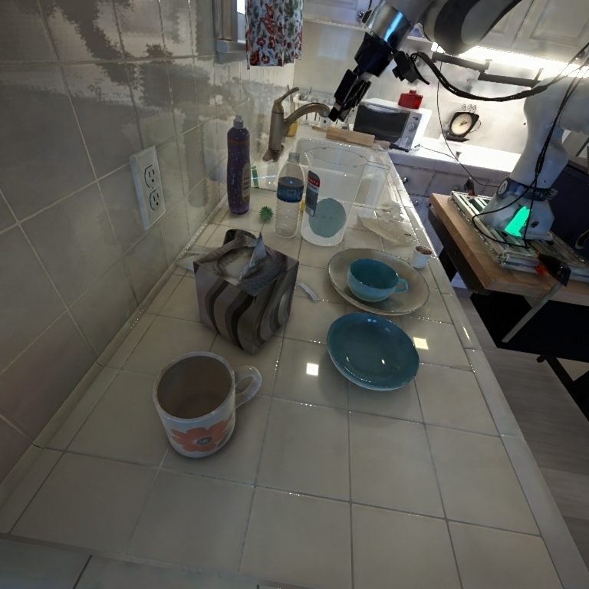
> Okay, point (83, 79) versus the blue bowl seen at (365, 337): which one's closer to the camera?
point (83, 79)
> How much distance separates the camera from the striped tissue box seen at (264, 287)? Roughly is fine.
39 cm
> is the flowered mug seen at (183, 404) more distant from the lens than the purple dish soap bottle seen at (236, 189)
no
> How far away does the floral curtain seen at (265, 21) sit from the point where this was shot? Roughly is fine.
68 cm
